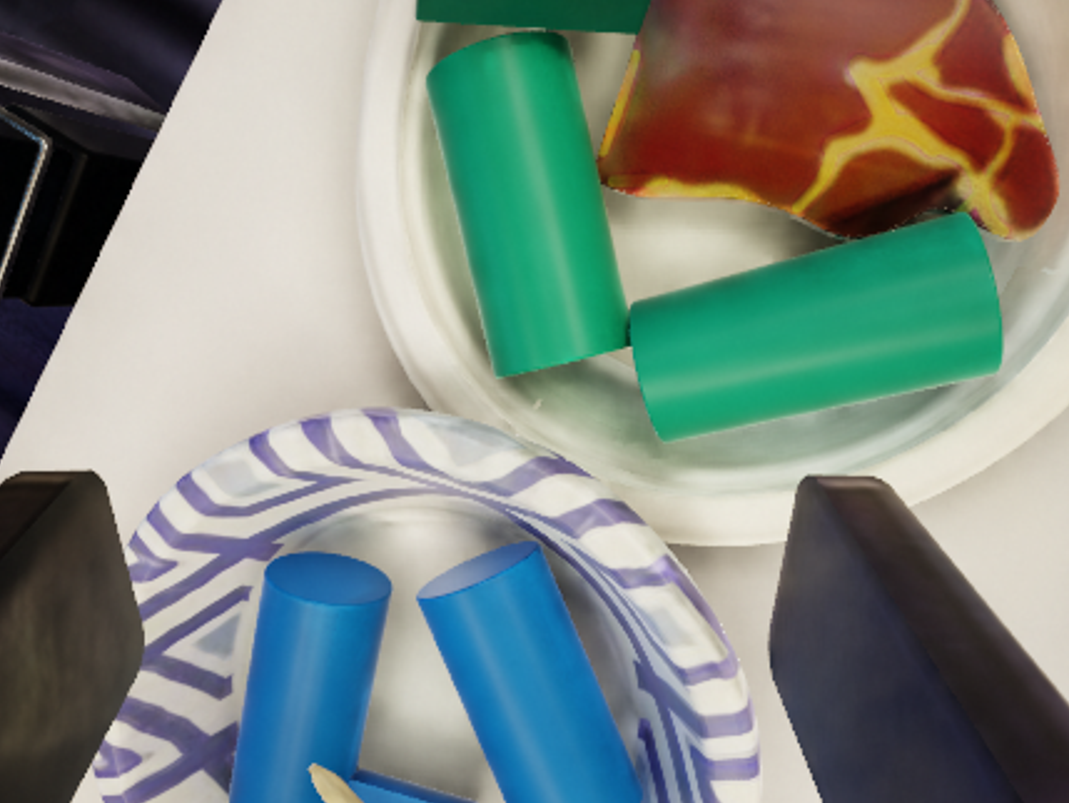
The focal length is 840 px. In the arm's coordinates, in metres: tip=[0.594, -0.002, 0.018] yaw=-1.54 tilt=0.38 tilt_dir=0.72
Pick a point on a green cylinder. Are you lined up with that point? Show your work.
Green cylinder: pixel (836, 327)
Where the gripper would land: (594, 402)
Error right in the picture ~ 0.044 m
Error up in the picture ~ 0.017 m
Picture right, in the arm's axes = (cos(yaw), sin(yaw)) = (cos(-1.54), sin(-1.54)) = (0.031, -1.000)
Picture up, in the arm's axes = (-sin(yaw), cos(yaw)) = (1.000, 0.031)
Move = error right * picture right + error up * picture up = 0.044 * (0.031, -1.000) + 0.017 * (1.000, 0.031) = (0.018, -0.043) m
Goal = tip + move = (0.594, -0.002) + (0.018, -0.043) = (0.612, -0.045) m
Distance to move = sqrt(0.018**2 + (-0.043)**2) = 0.047 m
Lined up (within 0.02 m)? 0.047 >= 0.02, so no
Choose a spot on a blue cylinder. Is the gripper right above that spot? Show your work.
Blue cylinder: pixel (337, 622)
Where the gripper would land: (594, 402)
Error right in the picture ~ -0.051 m
Error up in the picture ~ -0.046 m
Picture right, in the arm's axes = (cos(yaw), sin(yaw)) = (cos(-1.54), sin(-1.54)) = (0.031, -1.000)
Picture up, in the arm's axes = (-sin(yaw), cos(yaw)) = (1.000, 0.031)
Move = error right * picture right + error up * picture up = -0.051 * (0.031, -1.000) + (-0.046) * (1.000, 0.031) = (-0.048, 0.050) m
Goal = tip + move = (0.594, -0.002) + (-0.048, 0.050) = (0.546, 0.048) m
Distance to move = sqrt((-0.048)**2 + 0.050**2) = 0.069 m
Lined up (within 0.02 m)? 0.069 >= 0.02, so no
